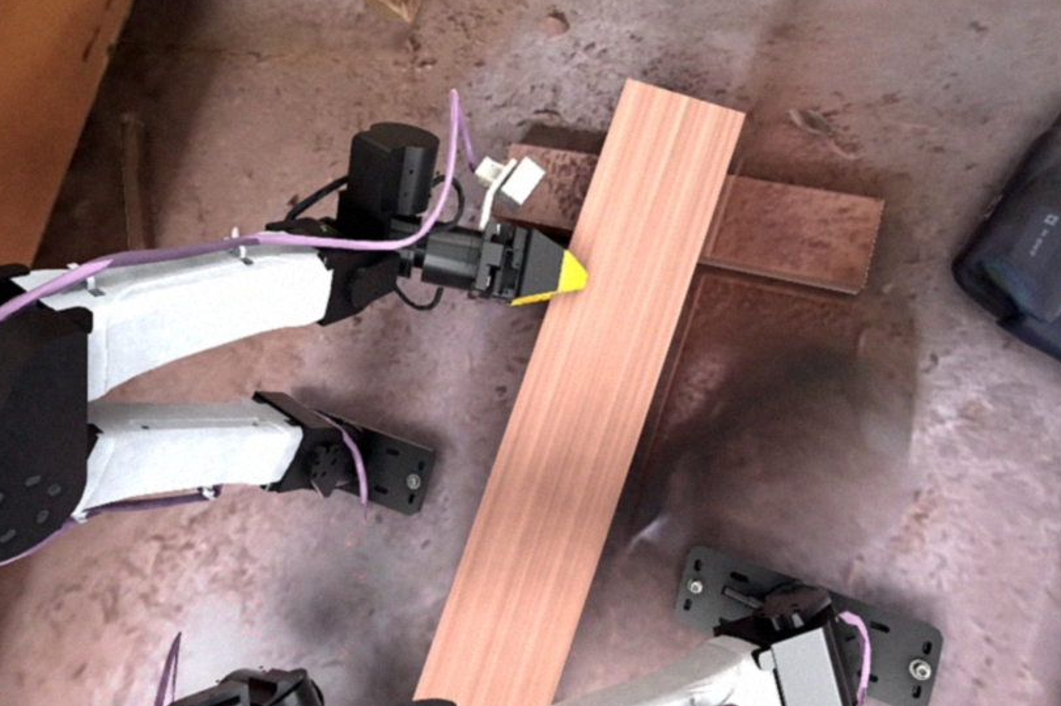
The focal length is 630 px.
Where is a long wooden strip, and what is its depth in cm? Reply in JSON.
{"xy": [533, 493], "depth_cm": 55.1}
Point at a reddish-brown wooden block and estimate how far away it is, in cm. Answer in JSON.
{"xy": [813, 247], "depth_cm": 56.4}
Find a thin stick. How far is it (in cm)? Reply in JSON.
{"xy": [141, 200], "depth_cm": 81.2}
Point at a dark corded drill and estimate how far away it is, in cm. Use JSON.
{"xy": [1045, 251], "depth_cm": 48.8}
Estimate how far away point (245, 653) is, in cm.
69.3
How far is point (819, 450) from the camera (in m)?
0.56
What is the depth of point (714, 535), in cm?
57.8
